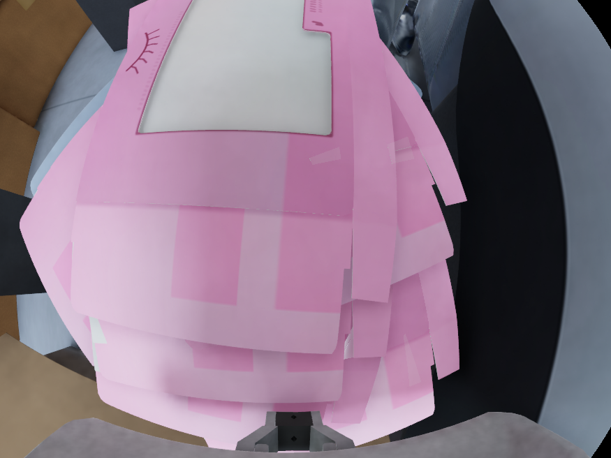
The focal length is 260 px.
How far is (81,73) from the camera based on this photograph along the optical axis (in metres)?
0.442

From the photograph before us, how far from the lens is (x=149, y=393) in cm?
11.9

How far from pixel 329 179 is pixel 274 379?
4.31 inches

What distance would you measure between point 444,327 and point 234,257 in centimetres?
13.8

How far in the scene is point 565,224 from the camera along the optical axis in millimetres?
84

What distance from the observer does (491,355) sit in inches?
4.86

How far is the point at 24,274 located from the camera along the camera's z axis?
0.670ft

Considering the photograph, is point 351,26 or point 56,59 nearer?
point 351,26

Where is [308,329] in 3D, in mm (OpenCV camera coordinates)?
(2, 47, 116)

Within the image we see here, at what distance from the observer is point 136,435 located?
64mm

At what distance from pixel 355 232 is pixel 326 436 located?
9.9cm

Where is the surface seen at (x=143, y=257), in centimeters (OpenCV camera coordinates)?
(-8.2, 1.4, 11.4)

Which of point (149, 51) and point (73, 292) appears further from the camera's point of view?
point (149, 51)

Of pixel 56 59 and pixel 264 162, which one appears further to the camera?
pixel 56 59

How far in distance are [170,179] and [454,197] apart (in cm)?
16.2

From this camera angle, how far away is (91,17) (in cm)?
31.4

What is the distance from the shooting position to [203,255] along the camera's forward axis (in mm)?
117
